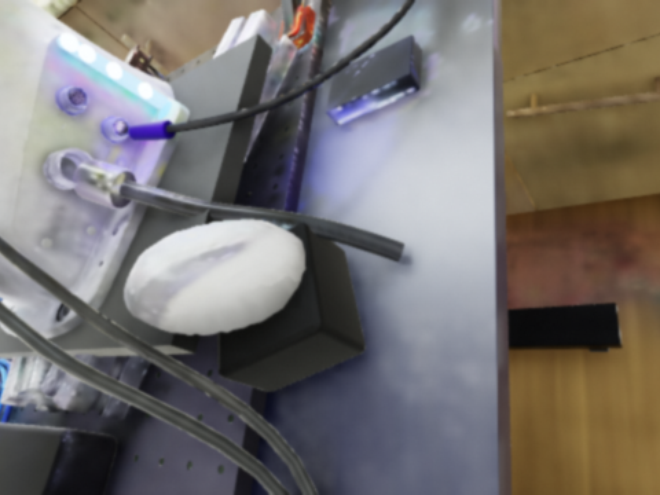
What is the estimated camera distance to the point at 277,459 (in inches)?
9.63

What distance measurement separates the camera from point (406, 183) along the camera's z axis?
10.81 inches

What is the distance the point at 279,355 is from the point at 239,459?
0.05 metres

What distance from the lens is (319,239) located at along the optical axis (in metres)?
0.25

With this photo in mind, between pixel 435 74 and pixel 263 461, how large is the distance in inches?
9.92

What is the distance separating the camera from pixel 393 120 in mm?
304

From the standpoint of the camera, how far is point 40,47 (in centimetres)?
27.8

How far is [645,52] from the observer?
1.906 ft

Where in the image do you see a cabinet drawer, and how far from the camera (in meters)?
(574, 109), 0.637 meters

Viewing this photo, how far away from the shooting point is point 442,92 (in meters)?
0.29

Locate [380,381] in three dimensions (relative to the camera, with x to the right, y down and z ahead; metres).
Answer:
(0.025, 0.066, 0.230)

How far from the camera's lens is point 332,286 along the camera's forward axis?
237 millimetres

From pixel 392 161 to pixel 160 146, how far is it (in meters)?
0.15

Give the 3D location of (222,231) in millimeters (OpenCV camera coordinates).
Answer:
(-52, -8, 226)

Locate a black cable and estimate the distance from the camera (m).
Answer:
[231,116], 0.274 m

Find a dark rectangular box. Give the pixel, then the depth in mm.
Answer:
[370,85], 306 mm

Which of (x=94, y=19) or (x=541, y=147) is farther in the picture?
(x=541, y=147)

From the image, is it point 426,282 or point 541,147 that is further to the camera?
point 541,147

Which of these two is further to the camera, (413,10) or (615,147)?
(615,147)

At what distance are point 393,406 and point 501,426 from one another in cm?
4.9
